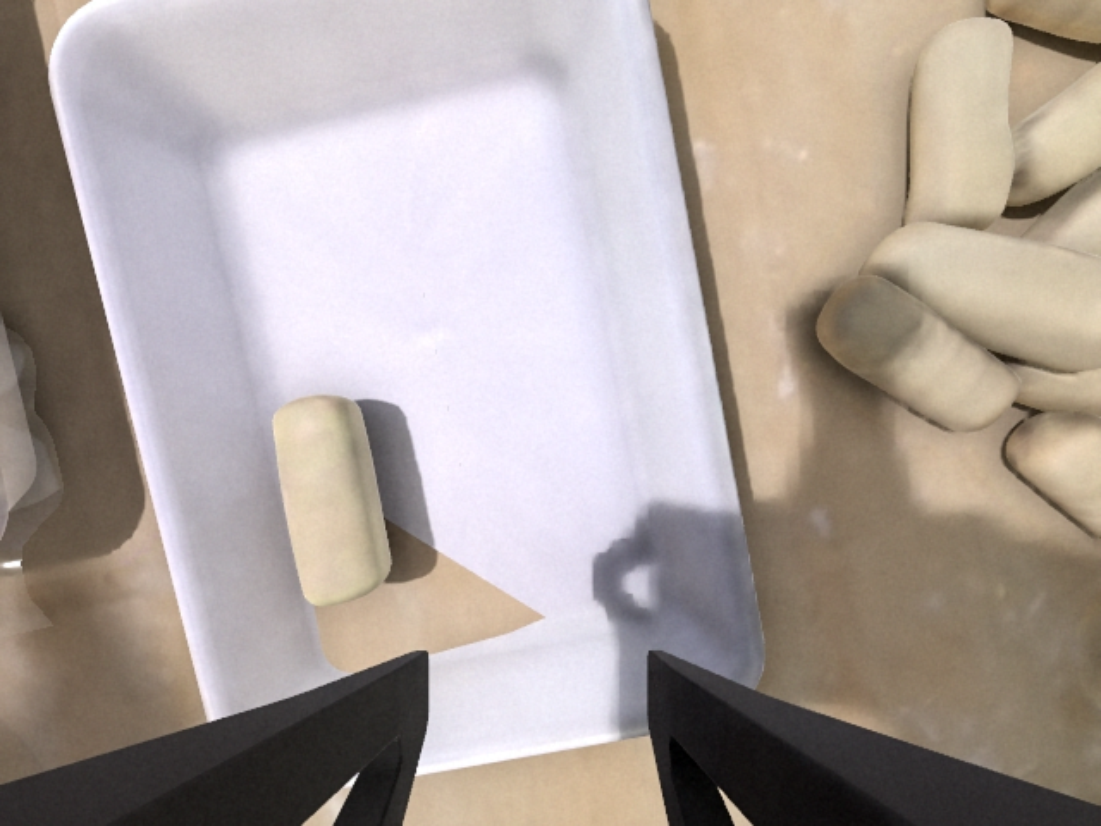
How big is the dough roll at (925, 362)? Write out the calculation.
Real size: about 6.5 cm
Opposite edges: (829, 298), (1003, 414)
Size in the image = sqrt((1003 - 829)^2 + (414 - 298)^2) = 209 px
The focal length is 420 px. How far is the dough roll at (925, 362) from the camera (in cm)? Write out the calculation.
Distance = focal length * real size / size in the image = 420 * 6.5 / 209 = 13.1 cm
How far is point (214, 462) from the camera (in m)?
0.134
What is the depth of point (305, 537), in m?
0.122
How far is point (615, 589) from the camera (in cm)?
15.0
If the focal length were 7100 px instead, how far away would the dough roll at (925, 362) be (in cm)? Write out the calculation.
Distance = focal length * real size / size in the image = 7100 * 6.5 / 209 = 220.8 cm
